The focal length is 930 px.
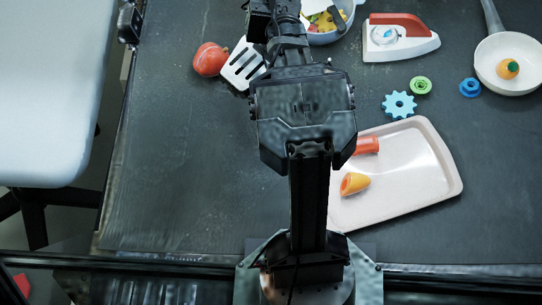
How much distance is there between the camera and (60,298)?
1.481 metres

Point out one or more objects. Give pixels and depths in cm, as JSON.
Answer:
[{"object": "white toy iron", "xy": [393, 37], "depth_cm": 148.8}, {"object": "blue flanged ring", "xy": [472, 81], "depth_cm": 146.4}, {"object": "light blue gear", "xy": [409, 103], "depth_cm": 144.9}]

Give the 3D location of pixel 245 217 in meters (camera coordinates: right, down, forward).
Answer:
(-0.037, 0.096, 1.365)

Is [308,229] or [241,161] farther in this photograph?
[241,161]

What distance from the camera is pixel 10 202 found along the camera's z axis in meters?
2.117

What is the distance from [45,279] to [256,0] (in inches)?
25.25

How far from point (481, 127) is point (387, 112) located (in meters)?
0.146

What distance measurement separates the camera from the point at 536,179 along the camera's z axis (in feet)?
4.537

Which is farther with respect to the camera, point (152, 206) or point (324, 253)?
point (152, 206)

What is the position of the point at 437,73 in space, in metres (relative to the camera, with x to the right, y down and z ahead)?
(0.267, -0.126, 1.490)

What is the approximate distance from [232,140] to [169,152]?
0.326 ft

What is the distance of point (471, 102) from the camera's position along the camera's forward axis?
4.787ft

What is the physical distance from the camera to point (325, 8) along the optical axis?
58.69 inches

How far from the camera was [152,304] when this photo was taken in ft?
4.266

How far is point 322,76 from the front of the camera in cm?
93.8

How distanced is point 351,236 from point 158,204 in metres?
0.290

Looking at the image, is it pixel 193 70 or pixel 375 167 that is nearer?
pixel 375 167

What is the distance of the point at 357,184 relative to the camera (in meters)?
1.356
